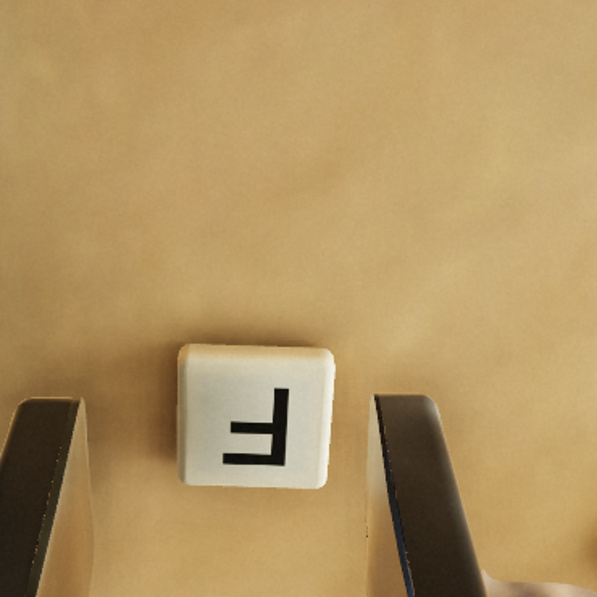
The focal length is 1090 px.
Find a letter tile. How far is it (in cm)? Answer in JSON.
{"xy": [241, 405], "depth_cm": 13.1}
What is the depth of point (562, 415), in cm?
13.6
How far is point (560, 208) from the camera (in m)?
0.125
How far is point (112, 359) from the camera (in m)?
0.134
